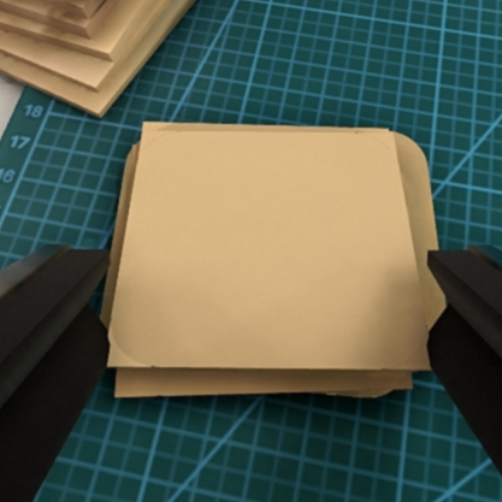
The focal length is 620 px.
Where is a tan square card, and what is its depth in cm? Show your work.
Position in the image: (240, 296)
Endpoints: (122, 249), (413, 251)
Span in the image = √((413 - 122)² + (251 - 249)²) = 291 px
True span ≈ 5.9 cm
Distance = focal length · true span / span in the image = 620 · 5.9 / 291 = 12.6 cm
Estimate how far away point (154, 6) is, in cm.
17.1
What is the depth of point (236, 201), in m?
0.133
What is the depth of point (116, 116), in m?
0.163
